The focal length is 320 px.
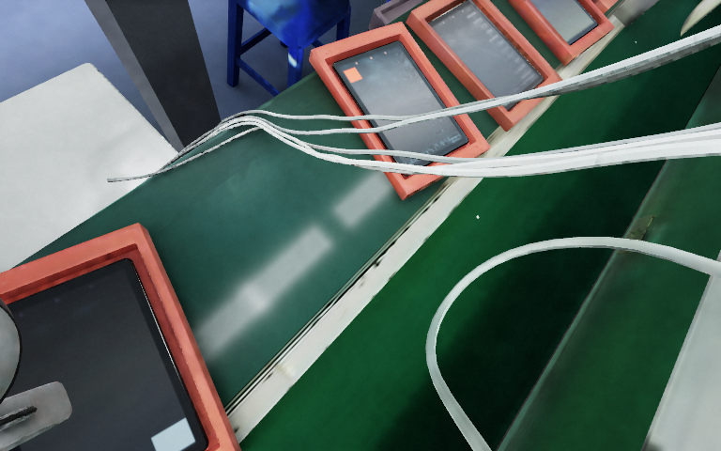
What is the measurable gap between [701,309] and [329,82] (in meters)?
0.548

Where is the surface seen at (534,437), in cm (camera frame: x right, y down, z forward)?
(24.7, 30.1, 45.3)

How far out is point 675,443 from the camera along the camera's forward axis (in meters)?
0.076

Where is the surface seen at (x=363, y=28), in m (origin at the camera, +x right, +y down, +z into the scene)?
(0.016, -0.978, 1.587)

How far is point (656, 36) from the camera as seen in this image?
892mm

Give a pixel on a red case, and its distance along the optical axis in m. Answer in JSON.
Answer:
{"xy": [129, 243], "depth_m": 0.382}

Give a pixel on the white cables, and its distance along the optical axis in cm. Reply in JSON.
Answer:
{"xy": [675, 145], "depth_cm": 9.8}

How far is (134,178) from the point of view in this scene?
437 mm

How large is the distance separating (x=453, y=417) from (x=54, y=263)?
45.3cm

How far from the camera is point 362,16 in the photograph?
5.271ft

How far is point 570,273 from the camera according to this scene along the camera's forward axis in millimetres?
598

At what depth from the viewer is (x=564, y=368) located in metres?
0.507

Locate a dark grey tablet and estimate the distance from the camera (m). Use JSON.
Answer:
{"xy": [464, 24], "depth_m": 0.672}

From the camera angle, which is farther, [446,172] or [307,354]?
[307,354]

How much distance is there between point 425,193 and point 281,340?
33.1 centimetres

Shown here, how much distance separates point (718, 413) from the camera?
7.5cm

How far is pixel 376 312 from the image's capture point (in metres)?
0.487

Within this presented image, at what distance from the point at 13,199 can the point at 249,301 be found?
0.491 m

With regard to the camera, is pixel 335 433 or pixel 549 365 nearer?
pixel 335 433

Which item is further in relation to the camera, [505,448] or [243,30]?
[243,30]
